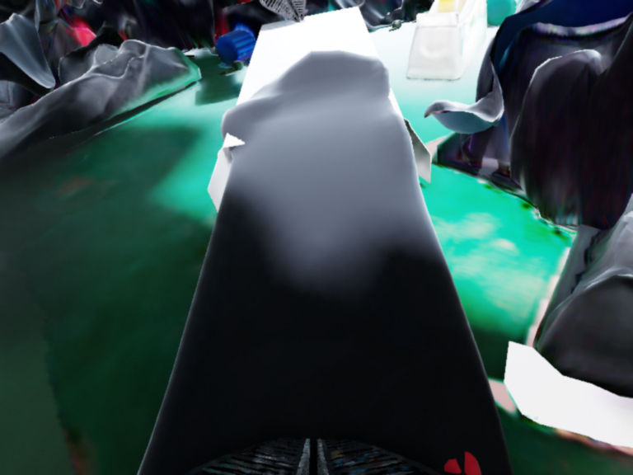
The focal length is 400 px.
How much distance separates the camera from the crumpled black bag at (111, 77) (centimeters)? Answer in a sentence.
The z-distance from the camera to the crumpled black bag at (111, 77) is 45.6 cm.
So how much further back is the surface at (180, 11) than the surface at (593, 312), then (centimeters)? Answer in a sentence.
The surface at (180, 11) sits deeper in the scene than the surface at (593, 312), by 43.9 cm.
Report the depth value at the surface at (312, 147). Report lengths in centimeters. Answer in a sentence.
The camera sees the surface at (312, 147) at a depth of 24.9 cm.
